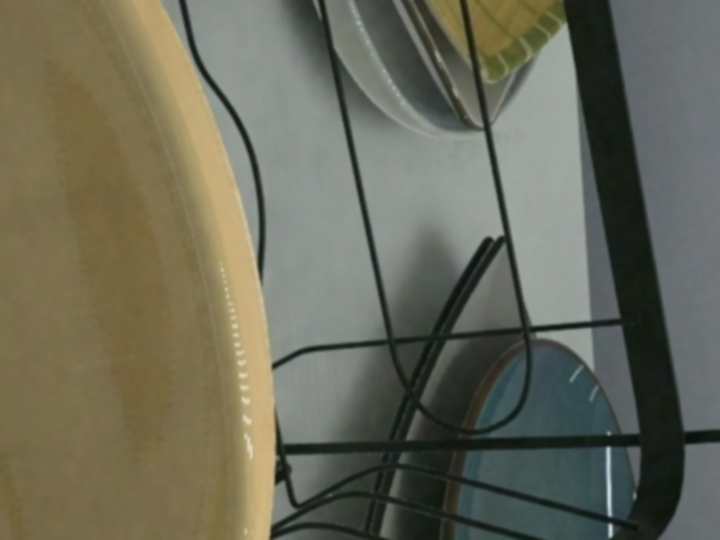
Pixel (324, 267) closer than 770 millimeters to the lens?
Yes

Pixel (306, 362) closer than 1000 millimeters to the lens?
Yes

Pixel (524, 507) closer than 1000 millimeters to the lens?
Yes

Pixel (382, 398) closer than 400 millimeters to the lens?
No

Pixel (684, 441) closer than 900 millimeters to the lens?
Yes

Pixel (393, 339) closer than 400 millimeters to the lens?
No

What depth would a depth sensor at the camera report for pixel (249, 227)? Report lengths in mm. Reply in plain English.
Pixel (249, 227) is at a depth of 571 millimeters.

